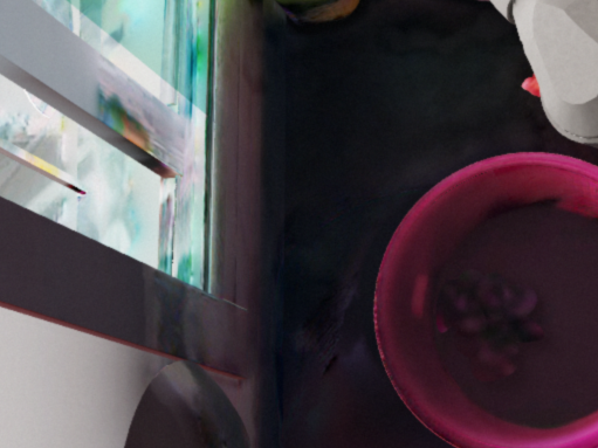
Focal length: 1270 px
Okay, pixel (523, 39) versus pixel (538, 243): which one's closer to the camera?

Pixel (523, 39).

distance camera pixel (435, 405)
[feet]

4.6 feet.

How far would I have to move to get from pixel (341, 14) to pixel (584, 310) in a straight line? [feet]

1.6 feet.

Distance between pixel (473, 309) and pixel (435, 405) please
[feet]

0.4 feet.

